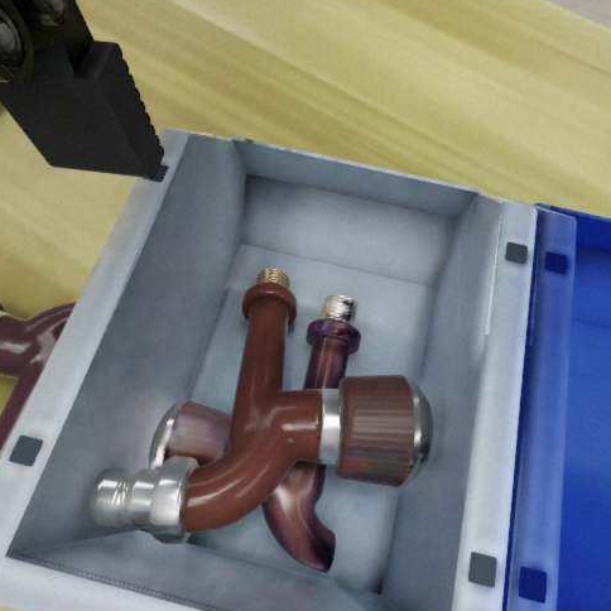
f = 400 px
nearer the camera, the brown faucet at (178, 496) or the point at (231, 557) ... brown faucet at (178, 496)
nearer the camera, the point at (232, 503) or the point at (424, 308) ... point at (232, 503)
nearer the camera, the point at (296, 360) or the point at (82, 328) ... point at (82, 328)
